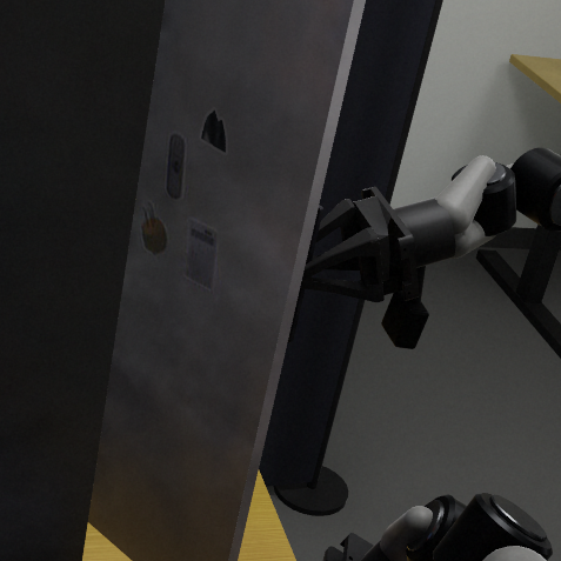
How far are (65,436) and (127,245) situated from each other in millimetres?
172

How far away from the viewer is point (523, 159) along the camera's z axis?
108.1 centimetres

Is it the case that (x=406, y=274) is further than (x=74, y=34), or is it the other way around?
(x=406, y=274)

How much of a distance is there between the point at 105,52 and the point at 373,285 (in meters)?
0.355

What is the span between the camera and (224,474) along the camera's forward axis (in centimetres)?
109.3

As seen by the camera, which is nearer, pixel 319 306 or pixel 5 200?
pixel 5 200

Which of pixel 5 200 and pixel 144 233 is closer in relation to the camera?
pixel 5 200

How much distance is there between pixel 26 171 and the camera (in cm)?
79.4

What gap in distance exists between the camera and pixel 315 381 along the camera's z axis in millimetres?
2615

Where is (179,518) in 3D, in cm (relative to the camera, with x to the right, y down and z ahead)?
(-9.9, 23.2, 115.5)

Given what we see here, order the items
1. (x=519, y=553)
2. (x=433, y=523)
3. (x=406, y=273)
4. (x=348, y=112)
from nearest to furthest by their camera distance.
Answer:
(x=519, y=553) → (x=433, y=523) → (x=406, y=273) → (x=348, y=112)

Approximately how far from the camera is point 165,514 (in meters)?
1.169

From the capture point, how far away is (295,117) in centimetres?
92.9

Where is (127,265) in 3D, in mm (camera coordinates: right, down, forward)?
(-144, -14, 1115)

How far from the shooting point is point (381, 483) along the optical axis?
2.884m

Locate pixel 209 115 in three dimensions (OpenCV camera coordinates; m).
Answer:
(-0.060, -0.139, 0.993)

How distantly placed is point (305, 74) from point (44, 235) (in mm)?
241

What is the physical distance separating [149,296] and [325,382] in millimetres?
1554

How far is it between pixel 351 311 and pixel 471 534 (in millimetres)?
1767

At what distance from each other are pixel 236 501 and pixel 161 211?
10.87 inches

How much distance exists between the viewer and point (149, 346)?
1.122m

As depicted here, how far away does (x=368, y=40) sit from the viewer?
222.1 centimetres

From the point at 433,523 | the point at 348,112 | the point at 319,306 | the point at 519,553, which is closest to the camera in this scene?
the point at 519,553
